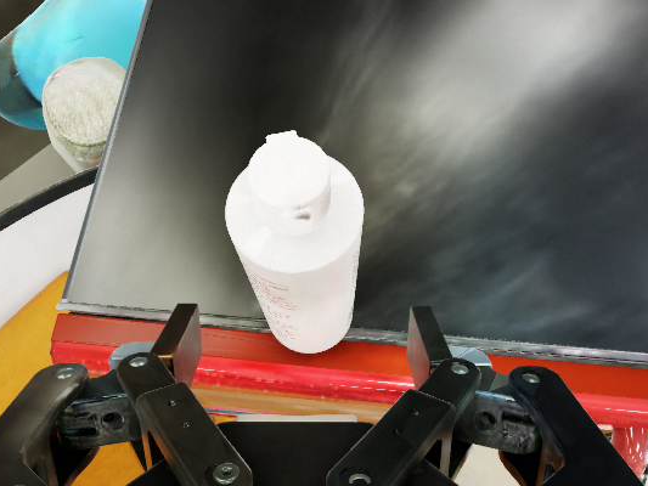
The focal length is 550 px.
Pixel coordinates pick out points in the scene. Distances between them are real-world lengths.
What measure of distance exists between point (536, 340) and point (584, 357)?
0.037 m

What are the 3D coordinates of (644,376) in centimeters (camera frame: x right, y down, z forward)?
(18.1, 7.5, 31.2)

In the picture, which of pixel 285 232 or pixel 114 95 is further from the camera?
pixel 114 95

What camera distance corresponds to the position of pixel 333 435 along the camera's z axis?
12.7 centimetres

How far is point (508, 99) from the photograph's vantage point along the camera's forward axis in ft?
1.258

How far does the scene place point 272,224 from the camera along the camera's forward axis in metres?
0.182

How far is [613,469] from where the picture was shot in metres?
0.114

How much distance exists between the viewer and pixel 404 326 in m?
0.321

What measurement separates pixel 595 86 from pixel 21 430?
39.8 centimetres

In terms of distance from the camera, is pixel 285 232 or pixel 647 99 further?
pixel 647 99

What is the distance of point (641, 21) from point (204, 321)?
1.248ft

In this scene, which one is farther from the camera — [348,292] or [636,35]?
[636,35]

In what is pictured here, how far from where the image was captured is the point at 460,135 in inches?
14.66

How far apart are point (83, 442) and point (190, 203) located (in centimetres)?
22.3

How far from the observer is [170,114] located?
383mm

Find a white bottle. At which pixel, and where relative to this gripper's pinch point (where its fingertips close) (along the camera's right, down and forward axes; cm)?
(286, 275), offset (-0.7, -1.7, -1.8)

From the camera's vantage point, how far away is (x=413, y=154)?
1.204 ft

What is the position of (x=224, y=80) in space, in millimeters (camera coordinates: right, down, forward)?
(-71, -116, 394)
